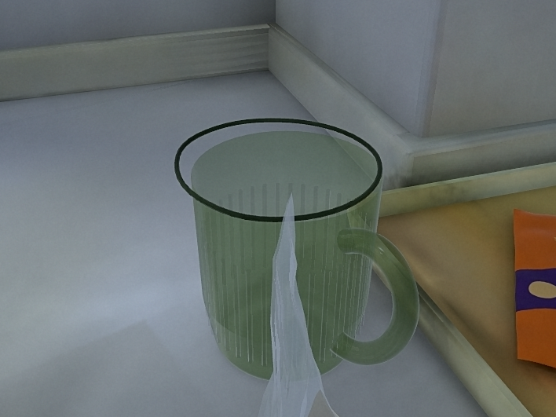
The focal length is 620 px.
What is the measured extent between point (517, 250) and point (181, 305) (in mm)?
182

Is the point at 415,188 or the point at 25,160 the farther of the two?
the point at 25,160

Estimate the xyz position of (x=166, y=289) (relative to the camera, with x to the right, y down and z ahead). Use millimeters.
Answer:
(-61, 44, 336)

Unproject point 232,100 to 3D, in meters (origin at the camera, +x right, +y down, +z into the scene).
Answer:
(-0.043, -0.100, 0.570)

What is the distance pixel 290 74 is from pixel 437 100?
214 millimetres

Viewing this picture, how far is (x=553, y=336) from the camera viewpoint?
277 mm

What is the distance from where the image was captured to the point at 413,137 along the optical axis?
39.7 centimetres

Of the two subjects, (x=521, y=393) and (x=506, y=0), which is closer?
(x=521, y=393)

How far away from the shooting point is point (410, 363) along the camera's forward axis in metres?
0.292

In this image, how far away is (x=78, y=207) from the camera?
40.9cm

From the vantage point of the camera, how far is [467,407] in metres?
0.269

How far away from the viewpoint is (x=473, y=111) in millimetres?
398

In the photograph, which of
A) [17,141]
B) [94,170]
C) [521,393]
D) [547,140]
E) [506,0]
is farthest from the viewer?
[17,141]

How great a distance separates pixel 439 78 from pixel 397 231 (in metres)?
0.097

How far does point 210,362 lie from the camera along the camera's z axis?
291 mm

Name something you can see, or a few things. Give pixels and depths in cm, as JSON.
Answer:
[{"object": "green clear cup", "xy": [330, 251], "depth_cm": 23.7}]

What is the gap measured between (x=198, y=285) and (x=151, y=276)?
2.9 centimetres

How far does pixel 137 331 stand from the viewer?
1.010 ft
